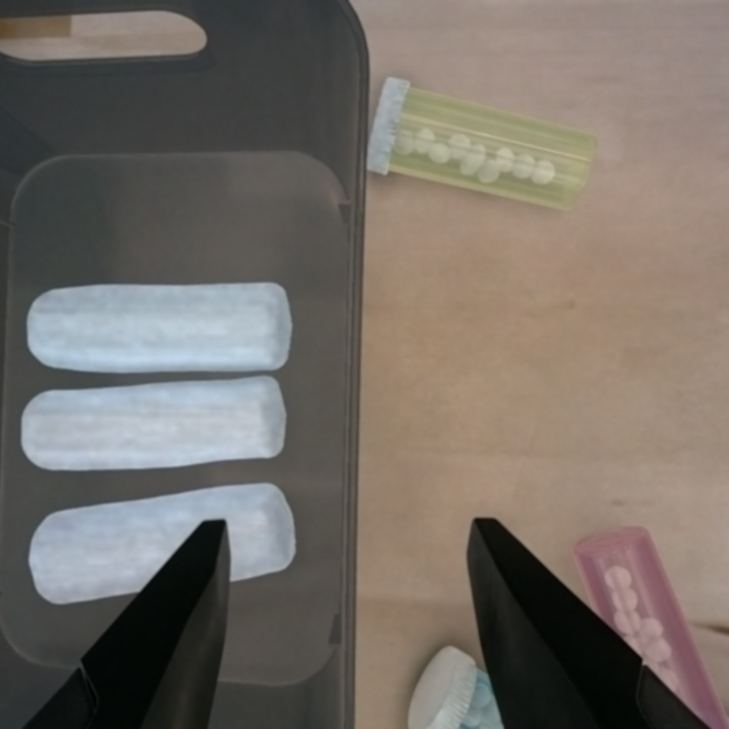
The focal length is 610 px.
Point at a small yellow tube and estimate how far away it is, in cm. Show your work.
Position in the image: (478, 143)
Edges: (396, 127), (589, 176)
Apparent span = √((589 - 396)² + (176 - 127)²) = 199 px
Actual span ≈ 5.6 cm
Distance from the camera = focal length · actual span / apparent span = 610 · 5.6 / 199 = 17.2 cm
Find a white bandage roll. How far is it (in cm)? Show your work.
Position in the image: (149, 337)
Edges: (27, 329), (291, 326)
Apparent span = √((291 - 27)² + (329 - 326)²) = 264 px
Actual span ≈ 7.9 cm
Distance from the camera = focal length · actual span / apparent span = 610 · 7.9 / 264 = 18.3 cm
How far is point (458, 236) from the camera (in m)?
0.20
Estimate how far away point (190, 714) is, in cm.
8.4
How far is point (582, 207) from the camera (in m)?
0.19
